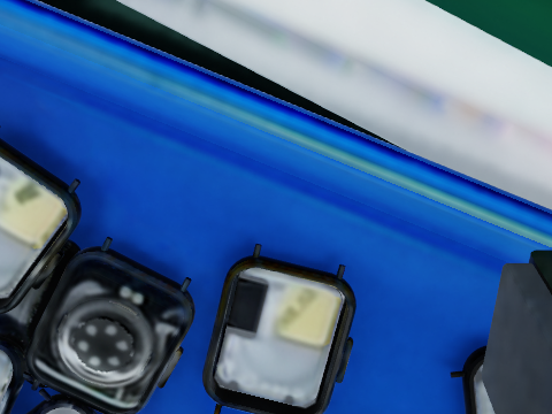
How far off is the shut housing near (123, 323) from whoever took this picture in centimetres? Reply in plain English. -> The depth of the shut housing near (123, 323) is 16.8 cm.
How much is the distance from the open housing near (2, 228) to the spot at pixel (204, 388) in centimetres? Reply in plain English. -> A string stretched from the open housing near (2, 228) to the spot at pixel (204, 388) would measure 7.0 cm.
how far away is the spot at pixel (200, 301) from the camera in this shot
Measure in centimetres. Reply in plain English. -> The spot at pixel (200, 301) has a depth from the camera of 18.1 cm.
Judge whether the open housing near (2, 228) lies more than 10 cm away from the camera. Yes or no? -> yes
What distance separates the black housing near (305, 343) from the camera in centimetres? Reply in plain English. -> The camera is separated from the black housing near (305, 343) by 17.9 cm.
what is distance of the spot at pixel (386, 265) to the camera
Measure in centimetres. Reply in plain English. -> Seen from the camera, the spot at pixel (386, 265) lies at a depth of 17.7 cm.
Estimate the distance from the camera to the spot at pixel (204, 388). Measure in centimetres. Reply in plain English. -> The z-distance from the camera to the spot at pixel (204, 388) is 18.5 cm.
